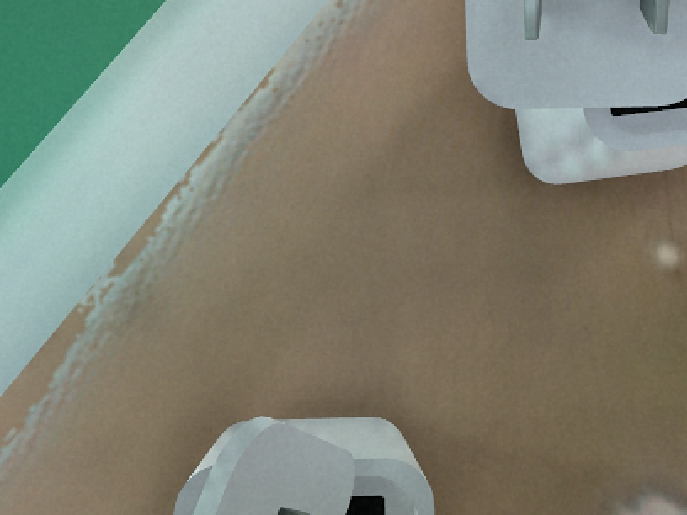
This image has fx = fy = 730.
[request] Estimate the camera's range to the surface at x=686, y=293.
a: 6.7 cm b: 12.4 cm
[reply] b
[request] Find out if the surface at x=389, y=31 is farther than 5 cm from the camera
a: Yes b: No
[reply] a
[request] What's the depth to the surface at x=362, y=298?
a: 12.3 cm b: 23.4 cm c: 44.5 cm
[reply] a
